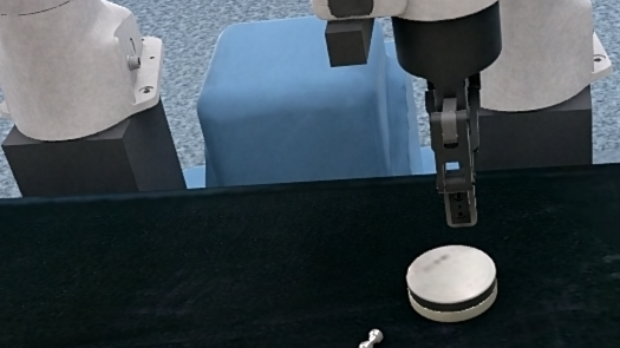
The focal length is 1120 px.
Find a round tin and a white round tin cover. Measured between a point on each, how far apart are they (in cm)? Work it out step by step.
Round tin: at (467, 312), depth ≈ 90.5 cm
White round tin cover: at (426, 281), depth ≈ 91.5 cm
Gap across the image ≈ 4.1 cm
Depth gap = 91.5 − 90.5 = 1.0 cm
Total distance = √(gap across the image² + depth gap²) = √(4.1² + 1.0²) = 4.2 cm
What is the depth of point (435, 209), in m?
1.03
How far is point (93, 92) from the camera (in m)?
1.20
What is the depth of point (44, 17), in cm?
114.0
